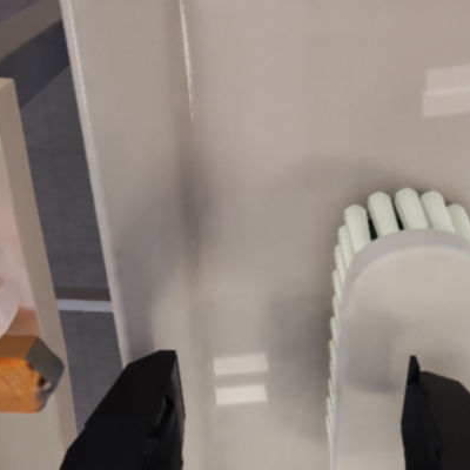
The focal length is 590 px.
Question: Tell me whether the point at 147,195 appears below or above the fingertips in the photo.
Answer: Above.

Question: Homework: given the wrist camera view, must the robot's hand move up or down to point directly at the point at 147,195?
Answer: Up.

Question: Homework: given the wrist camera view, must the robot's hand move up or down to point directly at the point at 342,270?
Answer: Up.

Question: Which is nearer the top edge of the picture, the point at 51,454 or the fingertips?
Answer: The fingertips.

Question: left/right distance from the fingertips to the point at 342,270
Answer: Right 0.012 metres.

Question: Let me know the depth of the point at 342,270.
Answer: 0.146 metres.

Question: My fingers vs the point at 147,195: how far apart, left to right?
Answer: Left 0.032 metres.

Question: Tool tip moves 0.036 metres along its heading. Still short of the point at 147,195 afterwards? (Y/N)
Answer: N.

